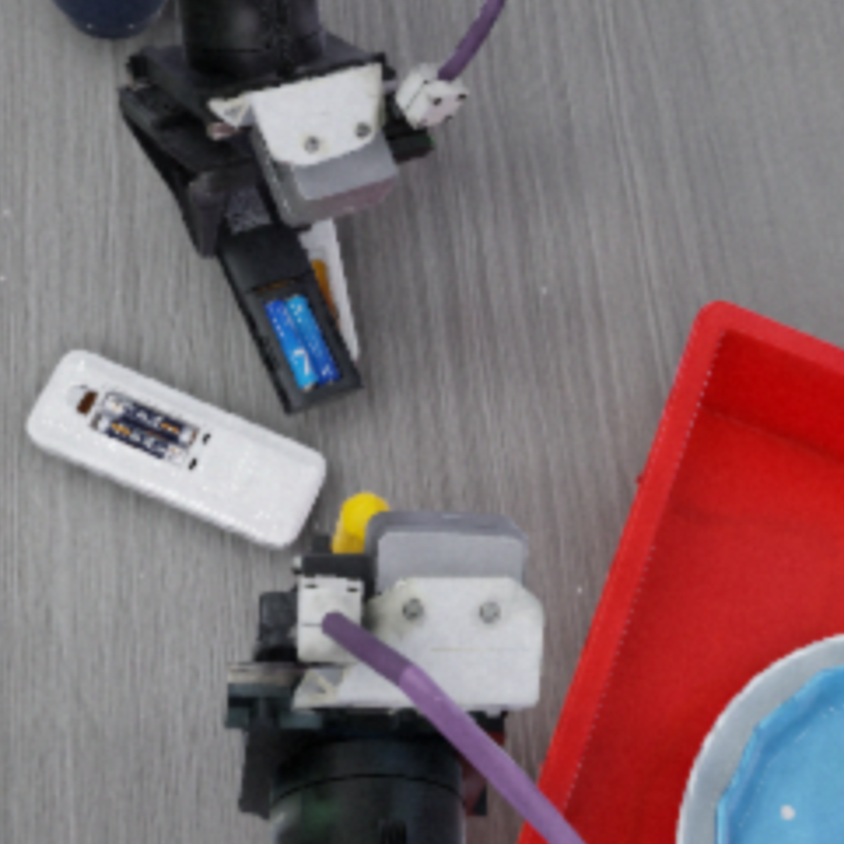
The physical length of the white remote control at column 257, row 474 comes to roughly thirteen centimetres.
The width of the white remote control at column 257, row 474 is five centimetres.
